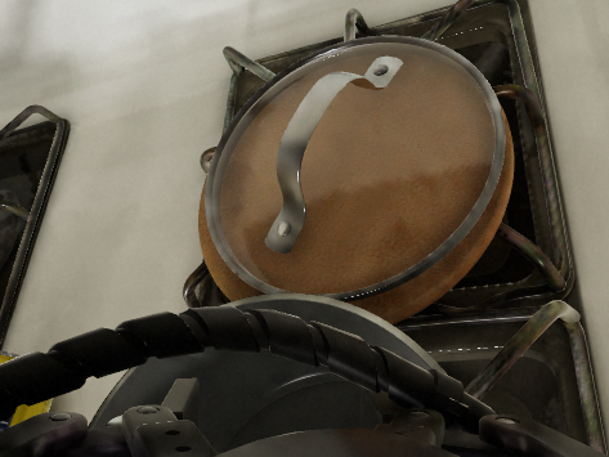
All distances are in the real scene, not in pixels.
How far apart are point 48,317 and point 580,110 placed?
377mm

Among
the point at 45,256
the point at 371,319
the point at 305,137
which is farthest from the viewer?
the point at 45,256

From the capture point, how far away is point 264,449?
67 millimetres

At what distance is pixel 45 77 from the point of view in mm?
601

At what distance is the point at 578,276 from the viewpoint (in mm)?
327

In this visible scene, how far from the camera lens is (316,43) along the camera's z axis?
0.476 metres

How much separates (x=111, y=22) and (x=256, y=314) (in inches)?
18.61

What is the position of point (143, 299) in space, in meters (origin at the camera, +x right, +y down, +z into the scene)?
(-0.109, 0.048, 0.430)

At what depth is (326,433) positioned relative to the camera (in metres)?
0.069

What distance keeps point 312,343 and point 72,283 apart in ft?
1.152

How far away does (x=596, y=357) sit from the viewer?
1.005 feet

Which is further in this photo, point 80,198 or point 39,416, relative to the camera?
point 80,198

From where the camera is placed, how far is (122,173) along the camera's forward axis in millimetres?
501

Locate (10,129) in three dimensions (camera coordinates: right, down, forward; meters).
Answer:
(-0.255, -0.086, 0.539)

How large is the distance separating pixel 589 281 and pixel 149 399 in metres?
0.216

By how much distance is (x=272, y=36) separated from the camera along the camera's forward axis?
50.5 cm

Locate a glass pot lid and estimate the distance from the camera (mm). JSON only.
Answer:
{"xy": [357, 210], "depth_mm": 314}

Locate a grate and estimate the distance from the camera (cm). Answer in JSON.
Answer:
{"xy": [585, 382], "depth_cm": 29.7}

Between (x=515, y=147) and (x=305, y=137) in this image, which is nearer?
(x=305, y=137)
